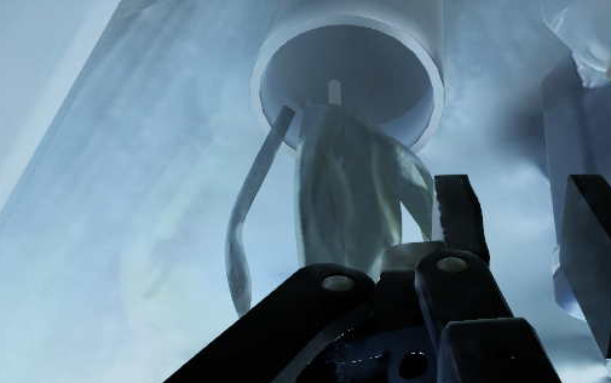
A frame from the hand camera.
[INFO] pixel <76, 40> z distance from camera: 54.9 cm.
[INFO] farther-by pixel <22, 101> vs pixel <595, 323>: 34.5 cm.
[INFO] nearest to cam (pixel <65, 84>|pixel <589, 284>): Pixel <589, 284>.
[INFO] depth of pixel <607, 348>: 14.1 cm.
